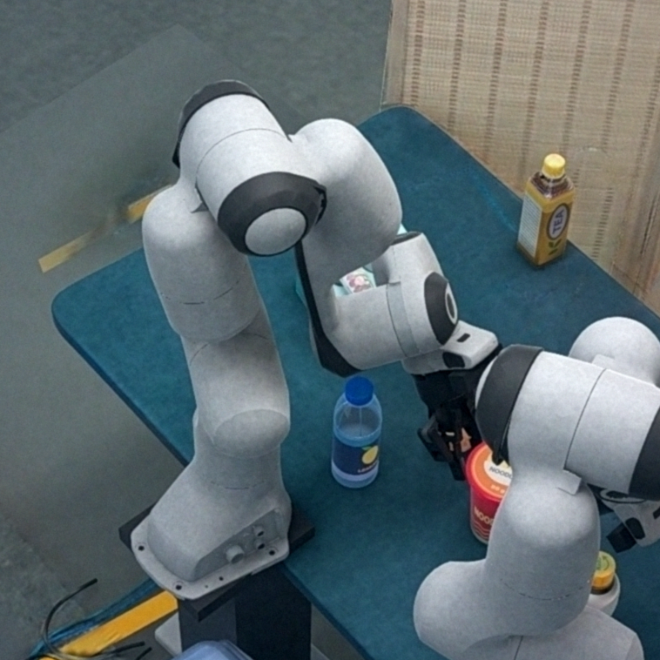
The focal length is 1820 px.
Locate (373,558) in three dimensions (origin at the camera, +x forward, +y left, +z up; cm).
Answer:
(246.2, -5.9, -30.9)

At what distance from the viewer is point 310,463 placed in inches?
100.67

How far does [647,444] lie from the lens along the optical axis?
5.599 feet

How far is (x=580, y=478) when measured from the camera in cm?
174.4

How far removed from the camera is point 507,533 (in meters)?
1.759

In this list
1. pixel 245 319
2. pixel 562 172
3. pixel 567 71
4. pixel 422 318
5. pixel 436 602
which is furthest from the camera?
pixel 567 71

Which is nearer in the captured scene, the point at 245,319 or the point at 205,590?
the point at 245,319

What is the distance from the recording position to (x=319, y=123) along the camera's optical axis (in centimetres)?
200.3

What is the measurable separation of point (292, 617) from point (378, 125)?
2.727 feet

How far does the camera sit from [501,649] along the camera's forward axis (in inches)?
76.16

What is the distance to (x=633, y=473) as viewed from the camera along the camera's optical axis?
1.717 m

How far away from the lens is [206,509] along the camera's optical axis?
2361 millimetres

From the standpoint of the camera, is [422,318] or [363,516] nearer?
[422,318]

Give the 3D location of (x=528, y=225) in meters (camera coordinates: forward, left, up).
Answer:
(2.745, -0.298, 0.158)

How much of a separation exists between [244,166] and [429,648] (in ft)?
2.569

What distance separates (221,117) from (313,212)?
0.146m

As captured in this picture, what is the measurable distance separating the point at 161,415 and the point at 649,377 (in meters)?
0.978
